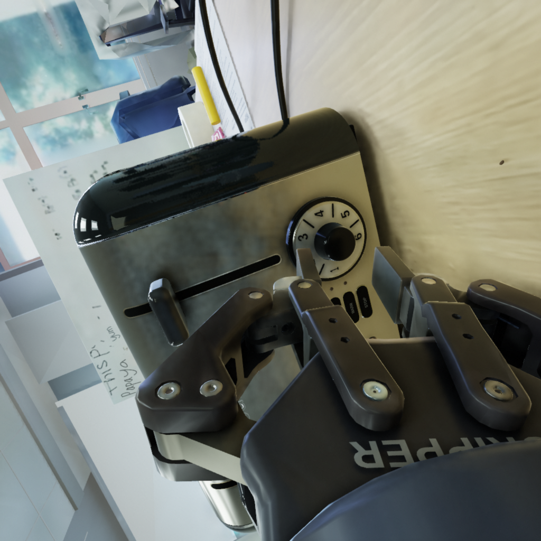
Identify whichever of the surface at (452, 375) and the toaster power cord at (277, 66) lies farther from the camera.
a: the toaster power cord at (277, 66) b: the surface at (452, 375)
a
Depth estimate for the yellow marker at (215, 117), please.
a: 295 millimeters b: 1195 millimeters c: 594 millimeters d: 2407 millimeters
c
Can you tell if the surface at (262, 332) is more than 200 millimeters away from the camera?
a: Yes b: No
b
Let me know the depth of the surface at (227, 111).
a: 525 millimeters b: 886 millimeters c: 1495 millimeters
a
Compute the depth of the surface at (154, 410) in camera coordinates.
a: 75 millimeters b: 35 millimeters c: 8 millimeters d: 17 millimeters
a
